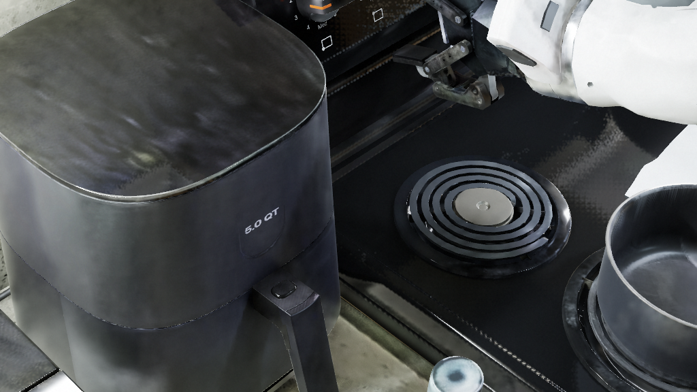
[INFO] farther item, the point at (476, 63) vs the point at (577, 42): The point at (476, 63).
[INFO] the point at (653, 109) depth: 0.763 metres.
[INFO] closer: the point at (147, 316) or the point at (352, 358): The point at (147, 316).
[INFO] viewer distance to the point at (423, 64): 0.955 metres.
